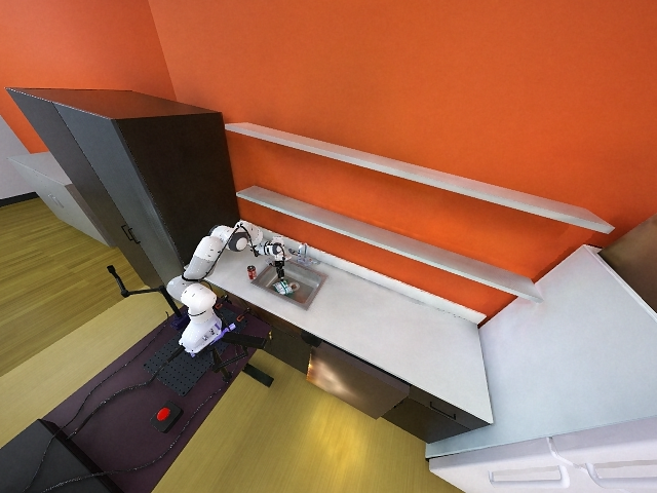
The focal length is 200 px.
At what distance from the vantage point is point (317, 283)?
5.527 ft

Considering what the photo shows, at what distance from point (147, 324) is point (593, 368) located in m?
3.063

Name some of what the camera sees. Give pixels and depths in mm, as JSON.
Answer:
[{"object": "drawer", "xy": [465, 421], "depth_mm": 1120}]

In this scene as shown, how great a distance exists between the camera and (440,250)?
4.117 ft

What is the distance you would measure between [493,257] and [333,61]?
1361 mm

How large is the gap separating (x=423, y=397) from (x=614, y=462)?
2.183 feet

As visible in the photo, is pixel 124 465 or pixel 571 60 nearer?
pixel 571 60

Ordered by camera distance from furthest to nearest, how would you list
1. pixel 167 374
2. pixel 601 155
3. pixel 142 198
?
pixel 142 198
pixel 167 374
pixel 601 155

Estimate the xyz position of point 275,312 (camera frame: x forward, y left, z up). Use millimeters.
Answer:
(1332, 351, -440)

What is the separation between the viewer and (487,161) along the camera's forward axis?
0.947 m

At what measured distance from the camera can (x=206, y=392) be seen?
1.004 meters

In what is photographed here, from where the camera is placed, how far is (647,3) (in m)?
0.597

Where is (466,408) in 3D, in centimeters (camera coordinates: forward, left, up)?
(105.3, -72.5, -84.9)

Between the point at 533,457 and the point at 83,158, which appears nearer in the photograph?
the point at 533,457

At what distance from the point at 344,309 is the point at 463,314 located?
87.8 centimetres

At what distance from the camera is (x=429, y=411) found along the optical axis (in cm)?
122.0

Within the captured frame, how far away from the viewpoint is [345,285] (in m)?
1.589

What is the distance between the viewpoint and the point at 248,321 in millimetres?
1314
